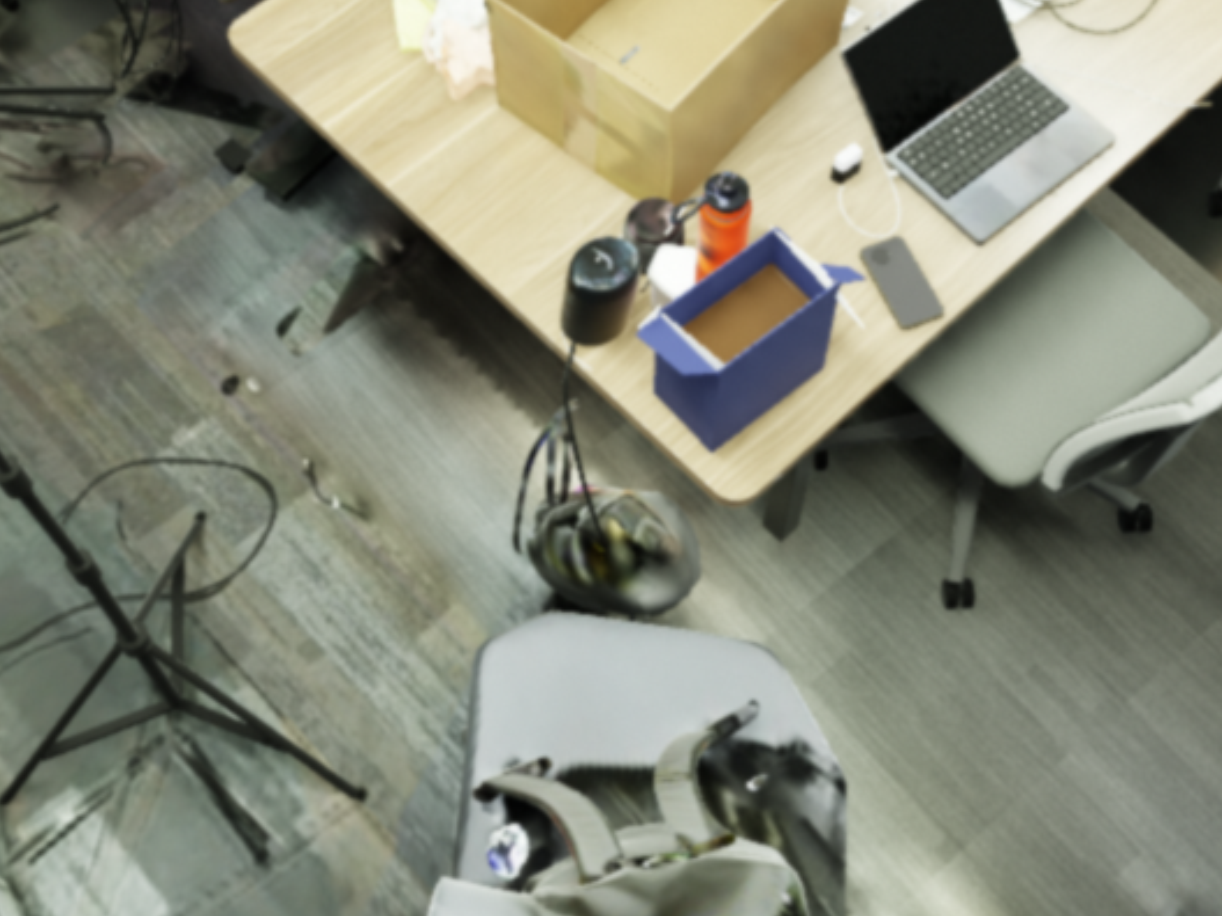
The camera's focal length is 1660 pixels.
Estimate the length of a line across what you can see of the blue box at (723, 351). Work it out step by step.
True span ≈ 32.6 cm
Edge pixels: (661, 399), (837, 265)
Span in pixels = √((837 − 661)² + (399 − 265)²) = 221 px
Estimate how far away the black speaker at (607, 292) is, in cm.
236.5
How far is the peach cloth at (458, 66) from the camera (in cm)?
263.9
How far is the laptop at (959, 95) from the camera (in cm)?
258.5
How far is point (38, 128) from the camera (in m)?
3.536
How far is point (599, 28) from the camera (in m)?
2.759
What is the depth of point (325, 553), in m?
3.085
